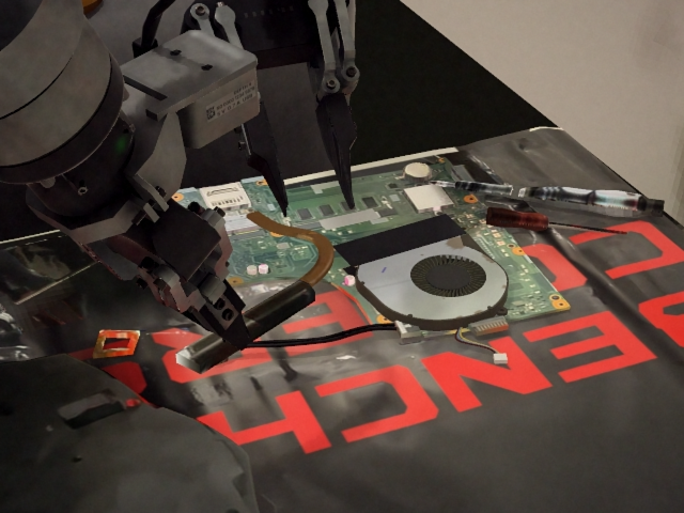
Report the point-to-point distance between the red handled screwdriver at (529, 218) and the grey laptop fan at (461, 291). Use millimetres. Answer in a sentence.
The distance of the red handled screwdriver at (529, 218) from the grey laptop fan at (461, 291) is about 92 millimetres.
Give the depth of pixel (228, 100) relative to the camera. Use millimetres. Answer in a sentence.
The image puts pixel (228, 100) at a depth of 663 millimetres.
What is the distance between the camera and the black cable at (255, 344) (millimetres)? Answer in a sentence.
The distance between the camera and the black cable at (255, 344) comes out to 873 millimetres.
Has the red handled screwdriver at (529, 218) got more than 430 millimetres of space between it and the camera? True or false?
True.
